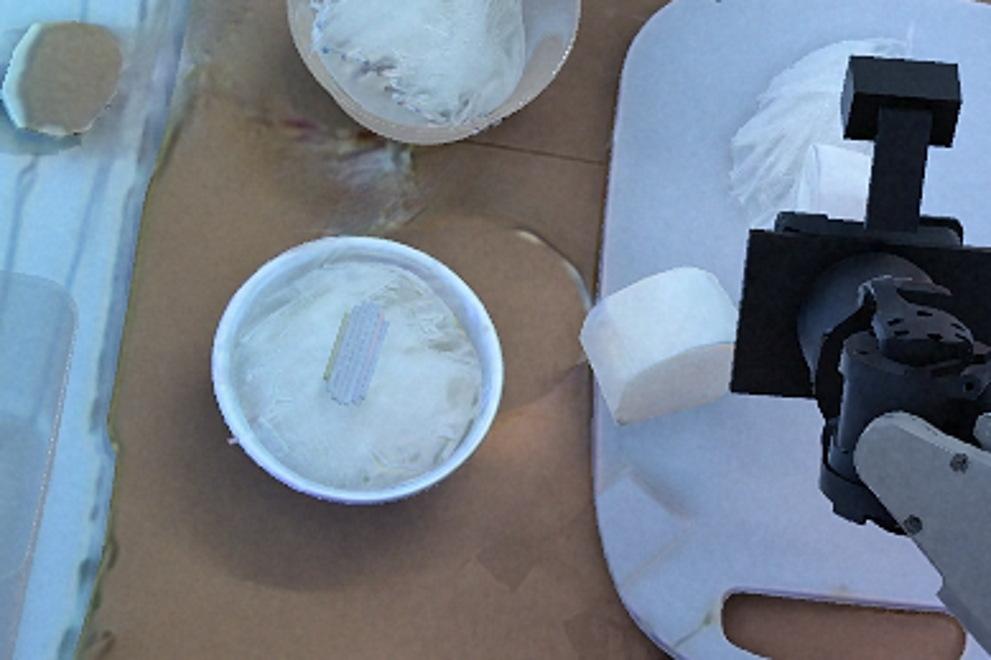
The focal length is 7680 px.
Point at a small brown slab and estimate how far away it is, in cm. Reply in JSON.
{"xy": [49, 98], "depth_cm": 313.2}
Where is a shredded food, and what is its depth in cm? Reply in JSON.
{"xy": [299, 335], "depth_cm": 305.2}
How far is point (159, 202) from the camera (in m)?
3.123
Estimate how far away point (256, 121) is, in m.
3.149
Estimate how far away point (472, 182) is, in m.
3.150
